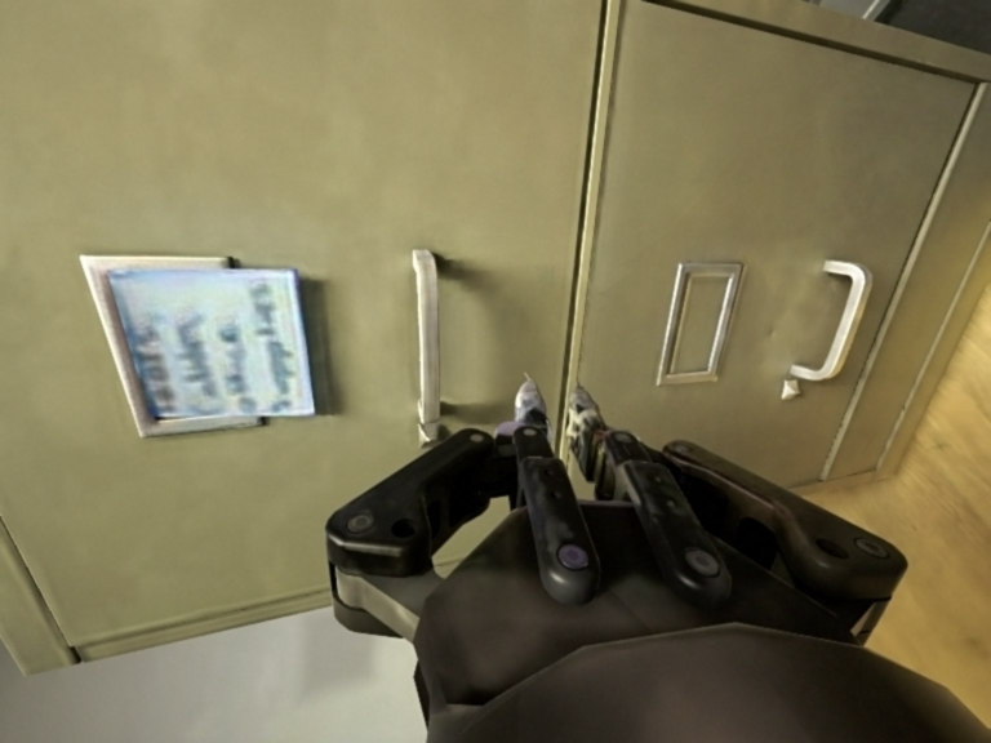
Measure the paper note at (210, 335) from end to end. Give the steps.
Physical span ≈ 7.5 cm
Edges: (210, 269), (210, 416)
Span in the image = 416 - 269 = 147 px
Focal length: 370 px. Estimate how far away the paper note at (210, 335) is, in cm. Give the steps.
Depth = focal length * physical span / span in the image = 370 * 7.5 / 147 = 18.9 cm
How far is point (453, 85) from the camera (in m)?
0.177
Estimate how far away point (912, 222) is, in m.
0.303
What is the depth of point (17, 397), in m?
0.169
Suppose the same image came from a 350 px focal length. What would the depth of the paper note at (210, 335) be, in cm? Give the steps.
Depth = focal length * physical span / span in the image = 350 * 7.5 / 147 = 17.9 cm
